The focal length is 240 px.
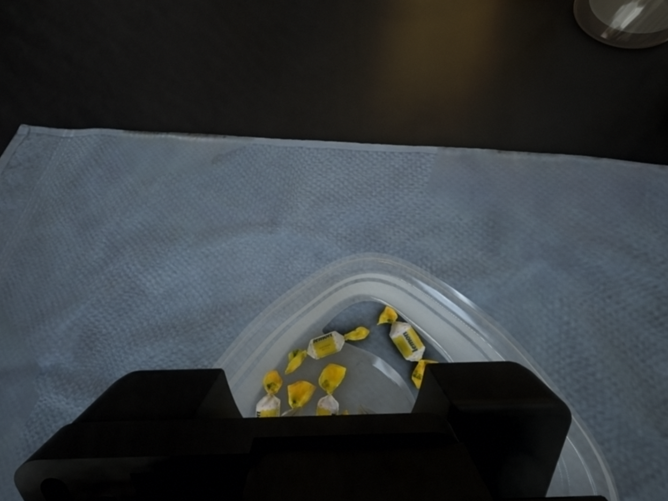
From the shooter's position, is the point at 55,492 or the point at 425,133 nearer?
the point at 55,492

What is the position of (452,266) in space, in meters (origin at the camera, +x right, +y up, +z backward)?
(0.087, -0.012, -0.180)

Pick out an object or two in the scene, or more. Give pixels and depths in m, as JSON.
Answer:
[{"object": "sweet", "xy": [325, 380], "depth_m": 0.160}]

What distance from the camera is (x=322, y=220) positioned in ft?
0.645

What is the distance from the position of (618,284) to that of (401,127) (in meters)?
0.195

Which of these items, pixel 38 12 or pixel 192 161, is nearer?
pixel 192 161

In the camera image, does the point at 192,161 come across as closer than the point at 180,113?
Yes

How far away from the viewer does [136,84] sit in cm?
25.8

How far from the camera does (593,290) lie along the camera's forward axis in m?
0.169

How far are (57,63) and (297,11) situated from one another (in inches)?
11.08

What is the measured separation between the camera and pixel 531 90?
218 mm

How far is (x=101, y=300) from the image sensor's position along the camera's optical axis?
0.620ft

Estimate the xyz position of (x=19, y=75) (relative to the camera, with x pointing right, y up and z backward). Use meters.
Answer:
(-0.362, 0.200, -0.277)

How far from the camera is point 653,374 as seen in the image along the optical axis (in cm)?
15.6

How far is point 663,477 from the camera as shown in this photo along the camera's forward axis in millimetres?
139

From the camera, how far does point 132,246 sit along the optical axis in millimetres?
202

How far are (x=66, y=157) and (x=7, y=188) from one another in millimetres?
58

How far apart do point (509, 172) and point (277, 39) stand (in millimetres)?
264
